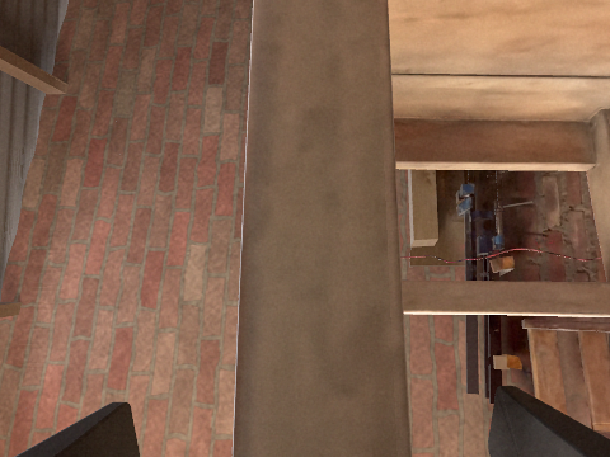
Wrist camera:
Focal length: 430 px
Q: What's the z-distance of the point at 469,305 from the camera?
1. 62.1 cm 2. 31.2 cm
A: 2. 31.2 cm
Q: What's the z-distance of the point at 298,330 from the camera?
1. 6.3 cm 2. 3.4 cm
A: 1. 6.3 cm
Q: What's the z-distance of the point at 510,61 from the camera?
1. 12.3 cm 2. 28.0 cm 3. 8.1 cm 4. 18.5 cm
A: 2. 28.0 cm
Q: What's the z-distance of the point at 328,62 from the camera?
1. 13.2 cm 2. 7.4 cm 3. 23.5 cm
A: 2. 7.4 cm
Q: What's the z-distance of the point at 370,339 from the camera?
1. 3.6 cm 2. 6.2 cm
A: 2. 6.2 cm
Q: What's the z-distance of the point at 300,250 from the camera?
1. 24.3 cm 2. 12.7 cm 3. 6.6 cm
A: 3. 6.6 cm
